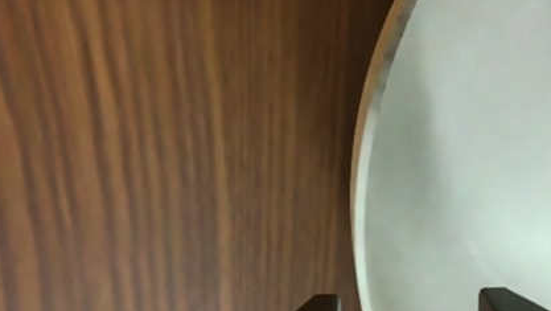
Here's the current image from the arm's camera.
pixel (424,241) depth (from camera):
18.7 cm.
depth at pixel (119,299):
18.0 cm.
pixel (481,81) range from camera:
17.8 cm.
